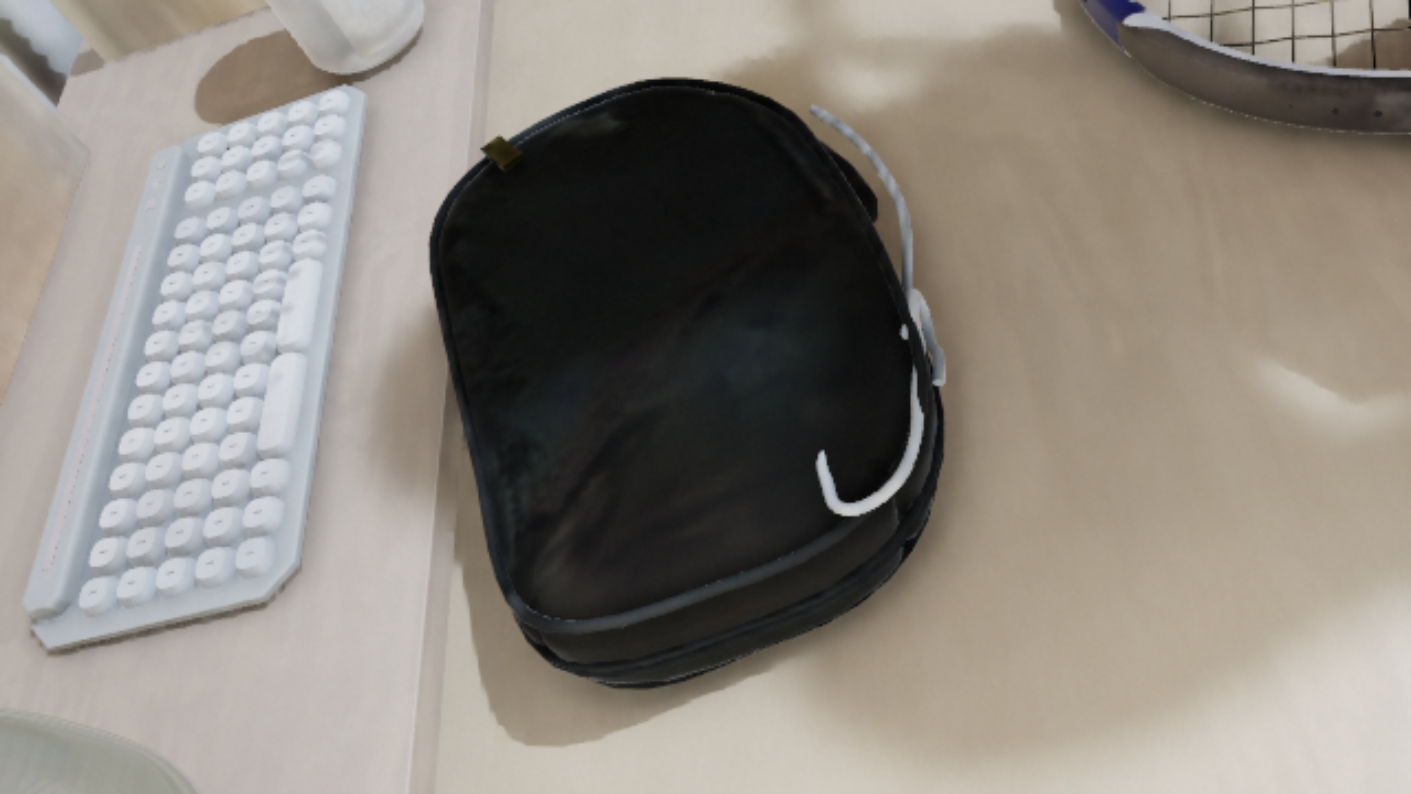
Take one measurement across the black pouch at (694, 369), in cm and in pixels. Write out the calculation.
Physical size ~ 14.9 cm
Endpoints: (467, 445), (905, 299)
Apparent size = sqrt((905 - 467)**2 + (445 - 299)**2) = 462 px
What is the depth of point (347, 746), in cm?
39.7
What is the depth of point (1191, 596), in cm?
35.2
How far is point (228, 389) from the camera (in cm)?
50.1
